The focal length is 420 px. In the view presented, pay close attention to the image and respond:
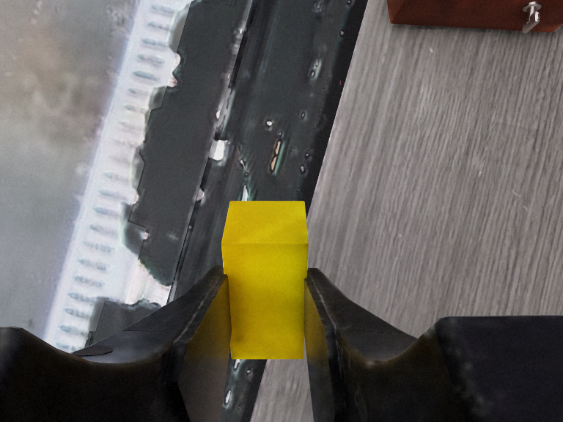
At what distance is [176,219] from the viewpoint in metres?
0.258

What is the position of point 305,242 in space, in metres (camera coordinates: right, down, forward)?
(0.007, 0.009, 0.122)

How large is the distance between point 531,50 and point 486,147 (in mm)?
65

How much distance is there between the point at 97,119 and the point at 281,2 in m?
0.136

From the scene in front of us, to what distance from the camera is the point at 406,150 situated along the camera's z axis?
258mm

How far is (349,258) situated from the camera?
0.258 metres

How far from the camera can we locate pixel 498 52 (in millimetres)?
257

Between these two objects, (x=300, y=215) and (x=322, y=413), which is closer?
(x=322, y=413)

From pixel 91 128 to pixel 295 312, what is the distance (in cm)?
19.8

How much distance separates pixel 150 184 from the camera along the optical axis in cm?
25.9

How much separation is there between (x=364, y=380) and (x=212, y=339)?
2.04 inches

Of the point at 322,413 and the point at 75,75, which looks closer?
the point at 322,413

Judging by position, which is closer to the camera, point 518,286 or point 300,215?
point 300,215

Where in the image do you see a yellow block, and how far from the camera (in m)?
(268, 259), 0.125 m

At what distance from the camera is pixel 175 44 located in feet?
0.868

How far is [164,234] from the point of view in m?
0.258

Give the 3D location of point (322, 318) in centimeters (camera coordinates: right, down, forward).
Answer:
(0.9, 2.4, 9.4)

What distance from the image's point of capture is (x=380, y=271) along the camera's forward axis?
0.256 meters
